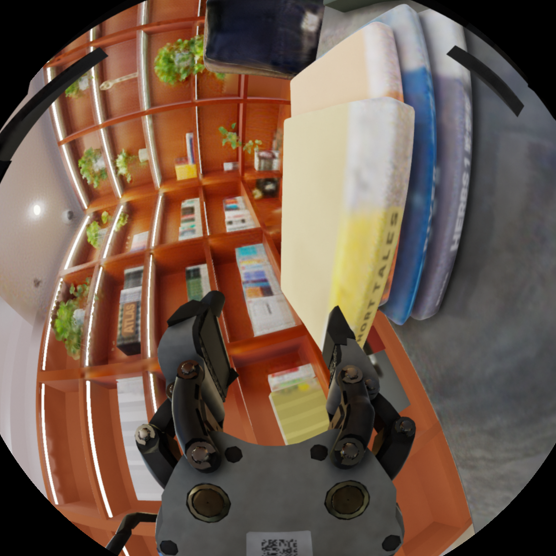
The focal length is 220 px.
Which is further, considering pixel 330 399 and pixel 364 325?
pixel 364 325

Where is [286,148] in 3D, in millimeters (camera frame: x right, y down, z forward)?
(8, -130, 196)

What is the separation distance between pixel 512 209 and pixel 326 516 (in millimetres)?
167

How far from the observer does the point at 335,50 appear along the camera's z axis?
104 millimetres

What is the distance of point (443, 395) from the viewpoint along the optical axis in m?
0.138

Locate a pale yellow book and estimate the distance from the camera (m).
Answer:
(330, 232), 0.154 m

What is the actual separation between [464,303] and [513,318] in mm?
42

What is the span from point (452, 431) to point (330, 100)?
12.14 inches

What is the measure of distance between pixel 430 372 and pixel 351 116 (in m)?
0.212

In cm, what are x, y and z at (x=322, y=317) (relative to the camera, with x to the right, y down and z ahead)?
(3.9, 3.4, 18.9)

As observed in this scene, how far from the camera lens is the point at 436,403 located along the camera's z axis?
0.145 metres

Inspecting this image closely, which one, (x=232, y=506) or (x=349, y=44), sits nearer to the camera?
(x=232, y=506)

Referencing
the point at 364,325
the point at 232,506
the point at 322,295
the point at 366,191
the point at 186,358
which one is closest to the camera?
the point at 232,506

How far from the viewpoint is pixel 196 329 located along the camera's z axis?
83mm

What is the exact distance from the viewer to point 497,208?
0.082 m

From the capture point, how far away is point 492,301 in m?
0.096

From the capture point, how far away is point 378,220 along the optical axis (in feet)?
0.347

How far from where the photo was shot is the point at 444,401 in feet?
0.444
